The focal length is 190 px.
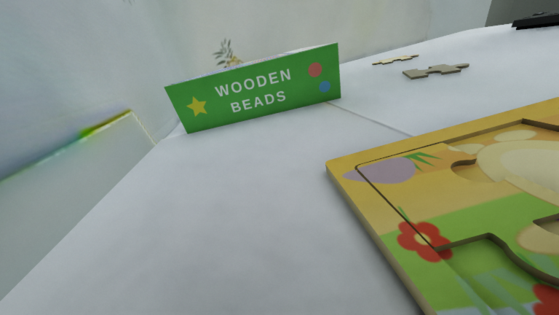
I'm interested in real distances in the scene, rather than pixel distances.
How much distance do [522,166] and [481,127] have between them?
30 mm

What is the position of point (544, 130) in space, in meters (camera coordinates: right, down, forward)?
(0.117, -0.012, 0.082)

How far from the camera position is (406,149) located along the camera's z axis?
0.289ft

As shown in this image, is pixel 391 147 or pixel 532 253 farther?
pixel 391 147

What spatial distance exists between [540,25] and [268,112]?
1.515 feet

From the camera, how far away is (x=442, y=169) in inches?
2.83

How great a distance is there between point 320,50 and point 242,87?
8.5 centimetres

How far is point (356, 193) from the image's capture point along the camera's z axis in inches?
2.80

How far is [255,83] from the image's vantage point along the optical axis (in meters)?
0.190

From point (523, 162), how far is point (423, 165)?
0.033 meters

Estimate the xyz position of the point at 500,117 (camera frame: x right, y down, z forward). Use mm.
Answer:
(112, -20, 94)

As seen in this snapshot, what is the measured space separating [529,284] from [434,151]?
2.10 inches

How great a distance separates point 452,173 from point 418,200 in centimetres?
2.1

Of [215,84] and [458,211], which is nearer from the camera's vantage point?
[458,211]

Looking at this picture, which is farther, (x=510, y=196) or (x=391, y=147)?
(x=391, y=147)

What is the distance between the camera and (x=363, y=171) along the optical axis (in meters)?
0.081

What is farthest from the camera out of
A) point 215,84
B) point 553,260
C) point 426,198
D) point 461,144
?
point 215,84

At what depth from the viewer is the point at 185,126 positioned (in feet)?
0.684

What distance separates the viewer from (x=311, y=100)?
0.661ft

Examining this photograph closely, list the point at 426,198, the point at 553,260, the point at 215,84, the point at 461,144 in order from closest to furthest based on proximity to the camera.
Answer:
the point at 553,260 < the point at 426,198 < the point at 461,144 < the point at 215,84

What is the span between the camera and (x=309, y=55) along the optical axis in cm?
18.0

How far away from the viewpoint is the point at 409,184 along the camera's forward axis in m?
0.069

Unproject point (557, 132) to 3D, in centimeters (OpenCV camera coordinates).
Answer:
(11.9, -1.1, 7.9)
